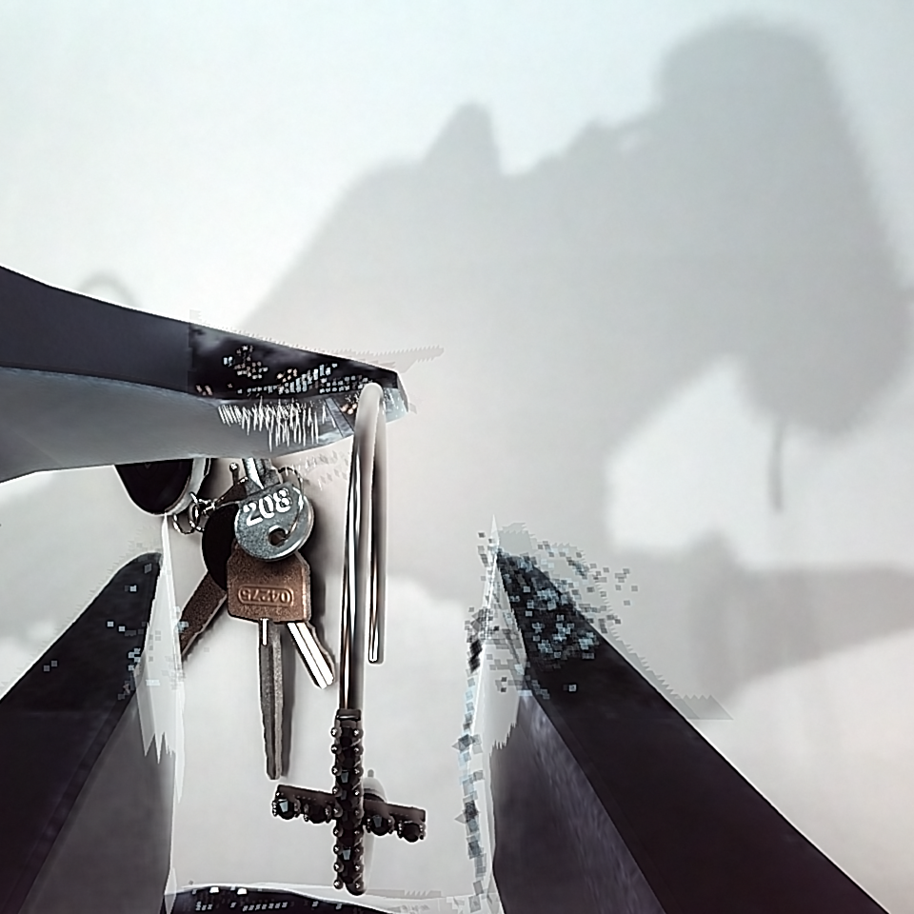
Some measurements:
Report the depth value at pixel (274,161). Give it in millimeters. Format: JSON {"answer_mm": 311}
What left-right shift would put the TCP in line with pixel (274,161)? Give it in millimeters. Format: JSON Count right as positive. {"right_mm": -12}
